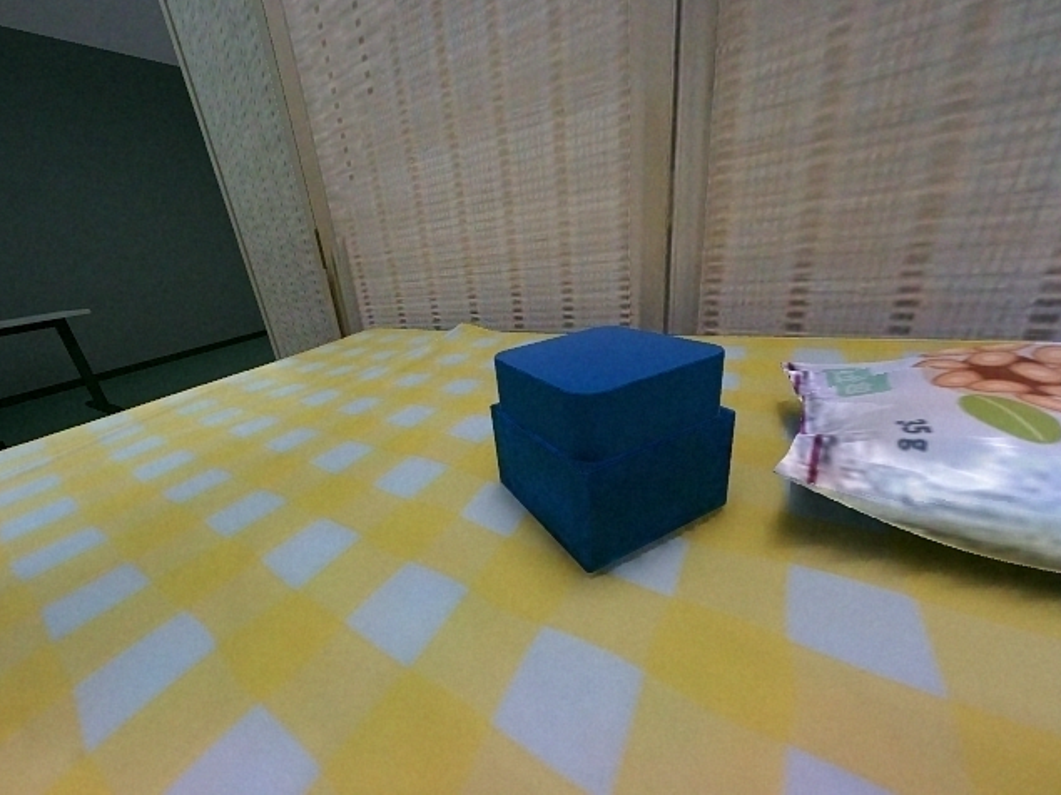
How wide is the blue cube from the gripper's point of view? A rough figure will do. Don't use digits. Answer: three inches
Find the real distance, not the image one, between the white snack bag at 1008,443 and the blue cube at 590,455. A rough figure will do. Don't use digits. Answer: four inches
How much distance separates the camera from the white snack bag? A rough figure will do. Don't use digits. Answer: four inches
